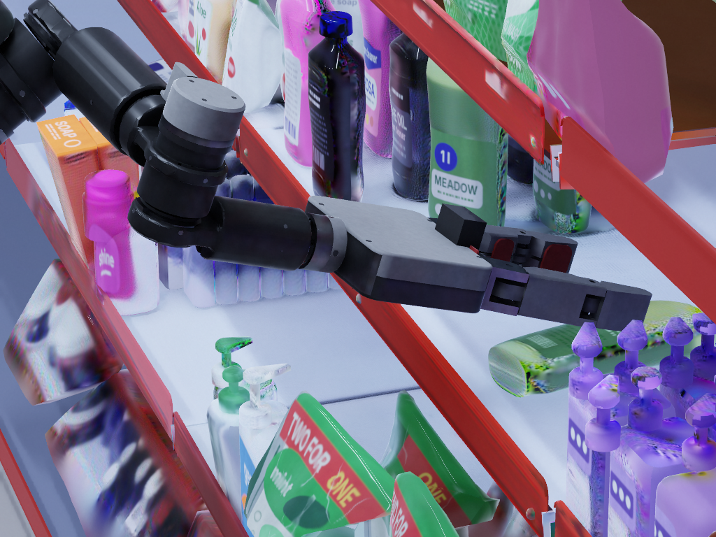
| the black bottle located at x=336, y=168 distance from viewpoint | 281cm |
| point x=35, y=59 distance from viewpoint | 238cm |
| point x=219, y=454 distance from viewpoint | 293cm |
